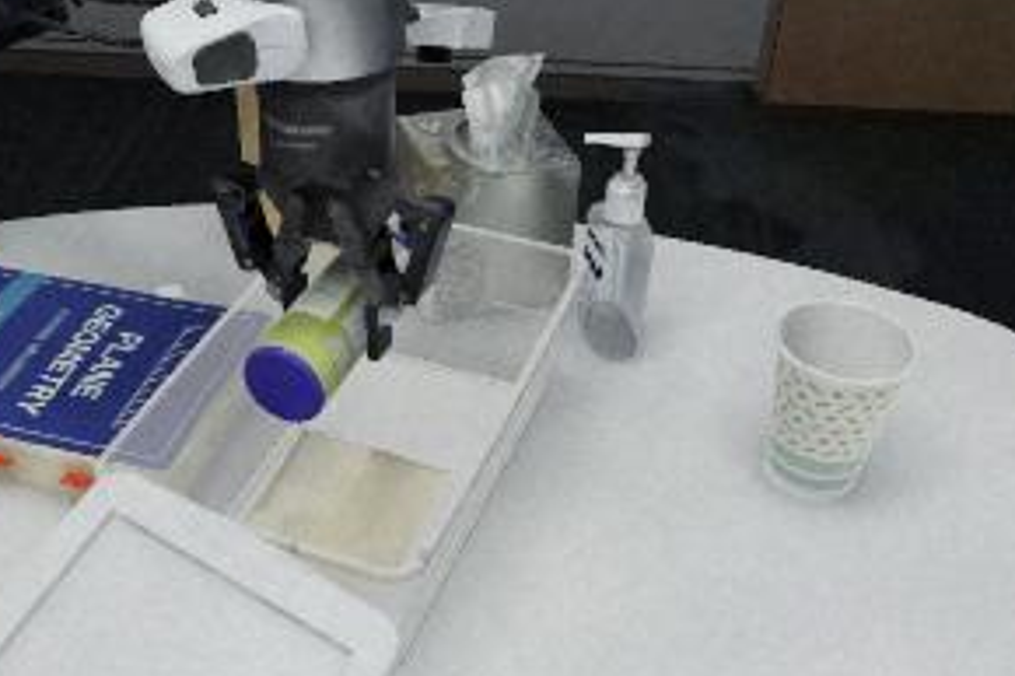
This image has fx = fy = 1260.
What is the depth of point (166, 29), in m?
0.604
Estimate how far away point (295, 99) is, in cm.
62.4
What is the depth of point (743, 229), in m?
2.443
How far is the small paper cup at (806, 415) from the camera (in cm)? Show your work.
Physical size ≈ 13.1 cm
Endpoints: (772, 479), (866, 305)
Apparent size = √((866 - 772)² + (479 - 305)²) = 198 px
Distance = focal length · physical size / apparent size = 1260 · 13.1 / 198 = 83.4 cm
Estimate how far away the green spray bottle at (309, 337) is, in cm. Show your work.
Physical size ≈ 4.9 cm
Endpoints: (283, 314), (349, 372)
Apparent size = √((349 - 283)² + (372 - 314)²) = 88 px
Distance = focal length · physical size / apparent size = 1260 · 4.9 / 88 = 70.2 cm
